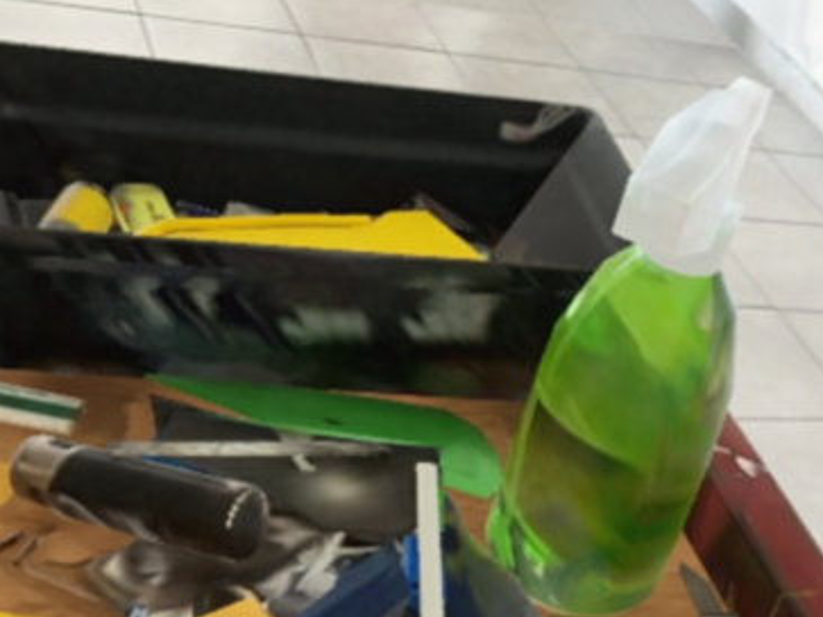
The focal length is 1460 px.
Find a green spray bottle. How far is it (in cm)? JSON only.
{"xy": [606, 482], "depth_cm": 54.1}
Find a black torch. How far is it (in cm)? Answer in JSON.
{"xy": [245, 509], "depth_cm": 51.1}
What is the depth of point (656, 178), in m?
0.473
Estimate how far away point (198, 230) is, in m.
0.663
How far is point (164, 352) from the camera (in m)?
0.615
